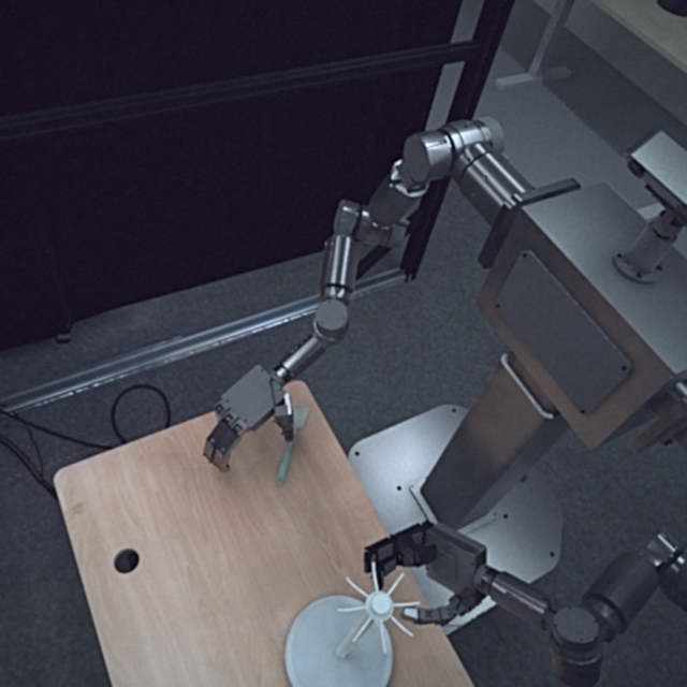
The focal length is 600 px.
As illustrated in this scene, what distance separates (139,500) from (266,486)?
0.270 m

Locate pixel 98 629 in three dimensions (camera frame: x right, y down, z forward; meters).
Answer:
(-0.460, 0.537, 1.128)

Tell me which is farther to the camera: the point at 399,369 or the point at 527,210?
the point at 399,369

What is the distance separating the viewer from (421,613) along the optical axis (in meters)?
0.968

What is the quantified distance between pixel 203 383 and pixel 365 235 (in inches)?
42.13

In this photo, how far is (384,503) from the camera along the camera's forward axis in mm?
1555

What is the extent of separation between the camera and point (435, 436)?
5.539 feet

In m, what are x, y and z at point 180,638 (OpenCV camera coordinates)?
(-0.308, 0.558, 1.138)

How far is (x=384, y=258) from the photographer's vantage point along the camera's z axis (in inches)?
103.84

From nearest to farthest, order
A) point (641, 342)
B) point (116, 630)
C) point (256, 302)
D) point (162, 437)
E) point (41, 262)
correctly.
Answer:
point (641, 342) → point (116, 630) → point (162, 437) → point (41, 262) → point (256, 302)

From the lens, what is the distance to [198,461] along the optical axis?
4.408 feet

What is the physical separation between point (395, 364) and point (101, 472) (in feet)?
4.148

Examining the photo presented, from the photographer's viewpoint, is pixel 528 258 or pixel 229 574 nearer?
pixel 528 258

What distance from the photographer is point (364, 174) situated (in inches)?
92.79

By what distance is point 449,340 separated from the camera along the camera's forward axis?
242.1 cm

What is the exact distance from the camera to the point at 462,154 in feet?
3.462

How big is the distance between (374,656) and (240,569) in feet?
1.018

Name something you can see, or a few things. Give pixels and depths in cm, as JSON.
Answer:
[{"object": "white hook stand", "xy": [327, 659], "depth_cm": 114.2}]
